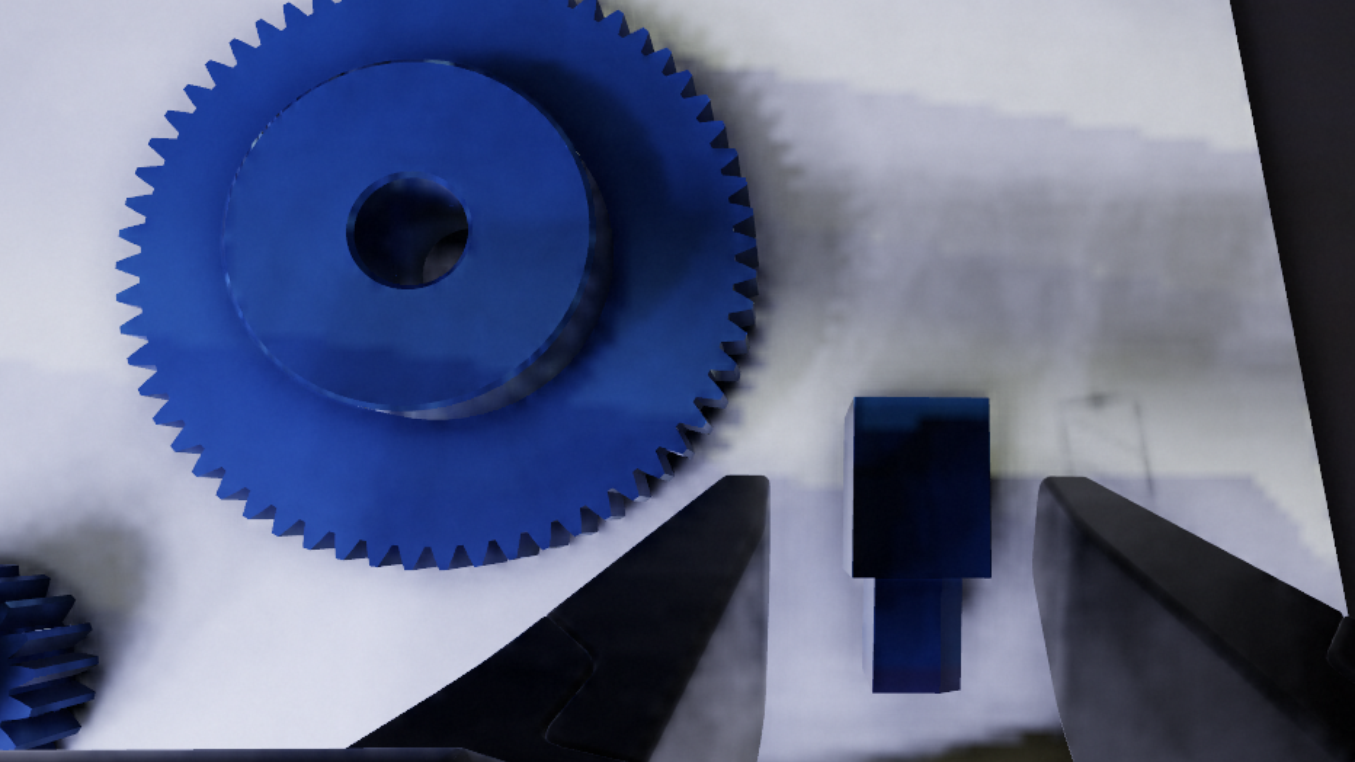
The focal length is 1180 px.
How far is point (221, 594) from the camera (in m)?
0.121
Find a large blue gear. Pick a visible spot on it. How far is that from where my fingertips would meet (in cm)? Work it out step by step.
Where the fingertips would meet: at (902, 532), depth ~ 10.9 cm
Large blue gear: at (378, 415), depth ~ 11.5 cm
Forward = object depth - fingertip depth = 11.5 - 10.9 = 0.6 cm
Right of the fingertips ~ -5.1 cm
Down from the fingertips ~ -1.0 cm
Distance = sqrt(forward**2 + right**2 + down**2) = sqrt(0.6**2 + (-5.1)**2 + (-1.0)**2) = 5.2 cm
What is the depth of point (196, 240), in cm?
11.7
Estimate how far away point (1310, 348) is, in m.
0.137
